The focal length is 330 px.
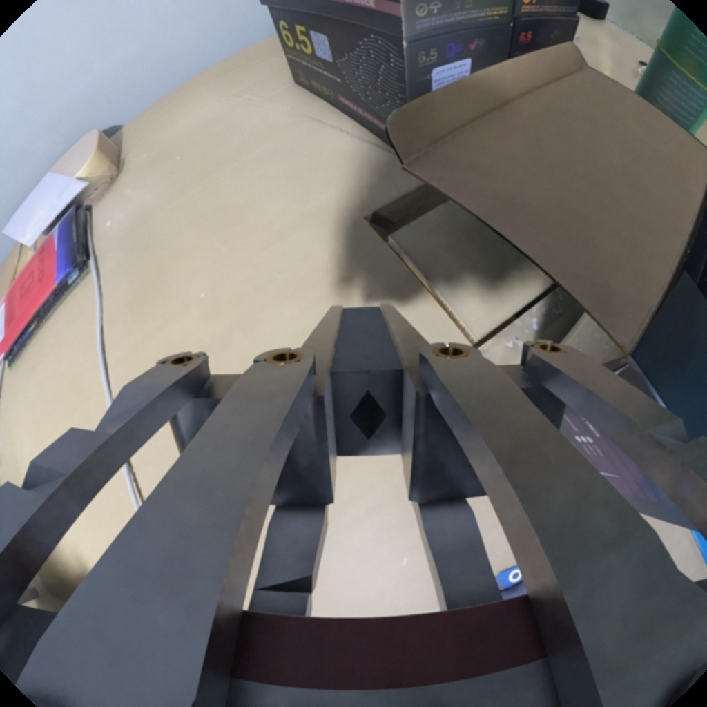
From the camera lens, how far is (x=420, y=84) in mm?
142

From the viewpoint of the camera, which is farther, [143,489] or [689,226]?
[143,489]

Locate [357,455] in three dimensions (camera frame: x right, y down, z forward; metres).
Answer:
(0.001, 0.021, 0.066)

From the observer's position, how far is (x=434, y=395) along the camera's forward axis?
0.138ft

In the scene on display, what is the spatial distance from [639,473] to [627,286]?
0.080 metres

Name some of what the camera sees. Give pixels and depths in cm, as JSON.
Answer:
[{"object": "white paper", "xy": [61, 186], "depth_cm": 21.2}, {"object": "white cable", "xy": [99, 299], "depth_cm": 21.3}]

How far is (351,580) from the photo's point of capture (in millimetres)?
150

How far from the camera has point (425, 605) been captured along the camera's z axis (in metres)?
0.141

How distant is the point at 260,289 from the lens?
194 mm

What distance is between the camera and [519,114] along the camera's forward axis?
0.325 feet

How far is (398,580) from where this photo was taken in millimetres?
147

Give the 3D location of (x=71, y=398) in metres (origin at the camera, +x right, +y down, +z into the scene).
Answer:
(-0.238, 0.038, 0.202)

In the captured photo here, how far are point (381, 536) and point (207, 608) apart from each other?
6.54 inches

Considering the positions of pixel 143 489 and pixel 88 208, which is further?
pixel 88 208

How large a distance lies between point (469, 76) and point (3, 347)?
1.474ft

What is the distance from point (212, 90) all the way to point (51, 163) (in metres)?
0.256

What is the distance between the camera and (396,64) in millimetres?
128

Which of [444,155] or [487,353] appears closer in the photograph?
[444,155]
